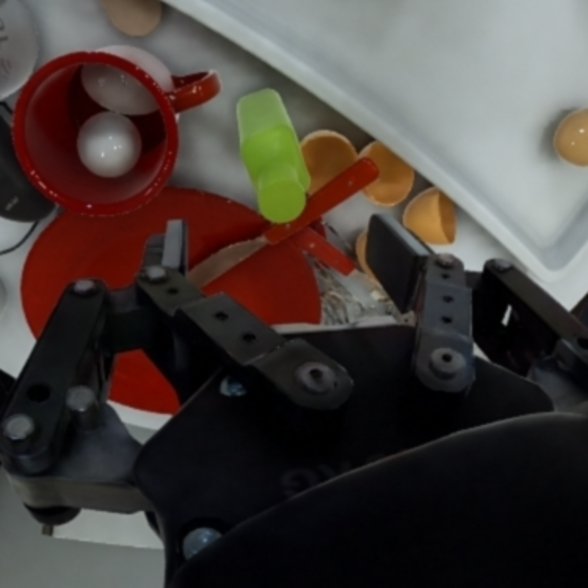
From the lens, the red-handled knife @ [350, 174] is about 0.270m away.
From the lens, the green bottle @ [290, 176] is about 0.192m away.
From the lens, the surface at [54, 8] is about 0.206m away.
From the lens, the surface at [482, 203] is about 0.319m away.
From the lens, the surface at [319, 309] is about 0.364m away.
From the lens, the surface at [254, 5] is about 0.228m away.
